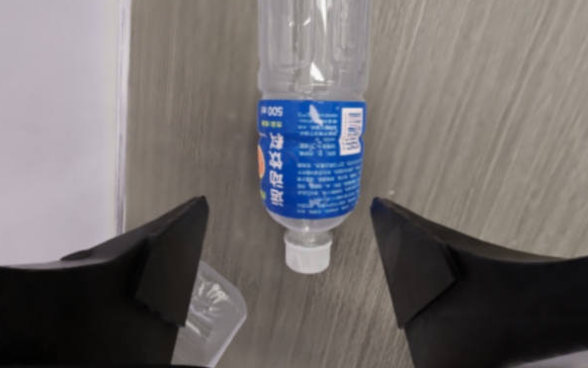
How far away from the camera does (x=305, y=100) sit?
14.5cm

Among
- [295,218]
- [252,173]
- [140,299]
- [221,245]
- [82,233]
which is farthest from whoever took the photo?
[82,233]

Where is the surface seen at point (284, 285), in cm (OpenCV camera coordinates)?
(-0.9, 8.6, 24.7)

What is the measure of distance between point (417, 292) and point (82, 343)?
99 millimetres

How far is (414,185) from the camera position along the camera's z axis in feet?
0.662

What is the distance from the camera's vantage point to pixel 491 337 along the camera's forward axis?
7.0 centimetres

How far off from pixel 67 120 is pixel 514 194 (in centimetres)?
33.4

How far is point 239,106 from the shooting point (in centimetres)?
22.1

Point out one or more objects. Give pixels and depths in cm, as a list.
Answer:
- clear bottle (315, 57): 13.9 cm

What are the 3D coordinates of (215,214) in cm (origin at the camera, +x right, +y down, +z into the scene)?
(-6.7, 2.6, 24.9)

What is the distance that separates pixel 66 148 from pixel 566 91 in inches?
13.92

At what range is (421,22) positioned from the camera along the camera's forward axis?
0.589 feet

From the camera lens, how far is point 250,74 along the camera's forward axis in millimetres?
214

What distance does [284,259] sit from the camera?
241 mm

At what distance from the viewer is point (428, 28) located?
0.588ft

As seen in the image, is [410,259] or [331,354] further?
[331,354]

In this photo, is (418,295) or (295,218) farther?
(295,218)

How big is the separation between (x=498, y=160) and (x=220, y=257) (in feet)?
0.723
